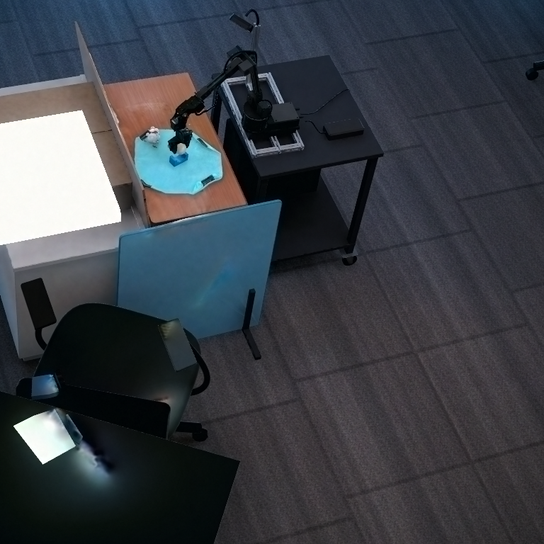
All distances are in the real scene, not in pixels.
> Length of the straight line joining the spot at 376,398 and the spot at 435,336? Roughly is fine.
0.4 meters
> How far does the long upright panel located at 91,69 lie from the point of view of this shot? Roughly is fine.
4.4 meters
> Is the spot at 149,355 more distant from the camera than 1.9 meters? Return a boolean.
true
> Please tell me the depth of the spot at 376,398 as seen from the camera. Roughly is fine.
4.7 meters
> Is the spot at 403,103 more than 10 meters from where the picture was taken? Return a boolean.
false
> How far does the camera sit from the spot at 404,190? Roughly is fine.
5.4 meters
> Find the depth of the spot at 409,486. Roughly is fine.
4.5 meters
